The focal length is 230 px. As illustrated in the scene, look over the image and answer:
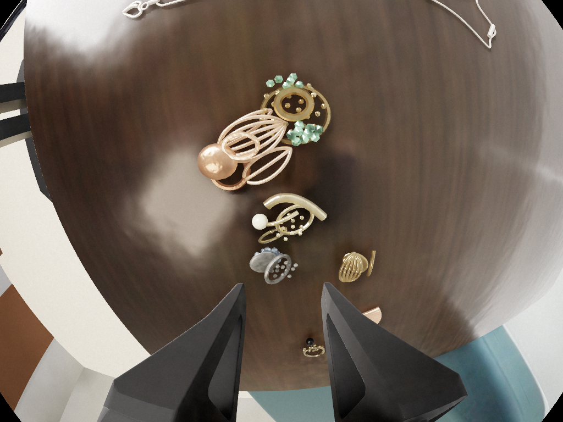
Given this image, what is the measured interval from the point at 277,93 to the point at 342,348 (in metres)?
0.108

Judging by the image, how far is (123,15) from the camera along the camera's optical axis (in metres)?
0.063

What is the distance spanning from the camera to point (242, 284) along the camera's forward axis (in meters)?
0.100

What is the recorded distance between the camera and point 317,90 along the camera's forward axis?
0.282 ft

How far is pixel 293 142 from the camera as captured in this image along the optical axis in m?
0.089

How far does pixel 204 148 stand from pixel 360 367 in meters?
0.096

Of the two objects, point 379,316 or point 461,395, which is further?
point 379,316

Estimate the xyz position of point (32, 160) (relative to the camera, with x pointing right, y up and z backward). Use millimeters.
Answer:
(-956, 195, -497)

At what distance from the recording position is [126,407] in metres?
0.027

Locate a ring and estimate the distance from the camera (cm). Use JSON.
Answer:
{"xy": [268, 261], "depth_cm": 11.3}

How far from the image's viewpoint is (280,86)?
0.085 metres

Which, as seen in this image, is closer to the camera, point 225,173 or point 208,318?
point 208,318

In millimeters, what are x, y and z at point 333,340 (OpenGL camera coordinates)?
(22, -56, -87)

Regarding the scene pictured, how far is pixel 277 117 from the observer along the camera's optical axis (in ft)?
0.293

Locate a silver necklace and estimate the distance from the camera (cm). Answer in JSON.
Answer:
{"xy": [141, 5], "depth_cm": 6.2}

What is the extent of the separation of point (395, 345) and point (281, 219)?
0.071m

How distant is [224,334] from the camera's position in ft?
0.215

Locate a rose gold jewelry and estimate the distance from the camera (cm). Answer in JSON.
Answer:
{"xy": [222, 163], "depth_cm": 9.0}

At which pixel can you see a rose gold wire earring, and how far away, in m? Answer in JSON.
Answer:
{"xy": [279, 128], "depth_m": 0.091}

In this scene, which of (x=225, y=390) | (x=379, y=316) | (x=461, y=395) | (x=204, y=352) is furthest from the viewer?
(x=379, y=316)
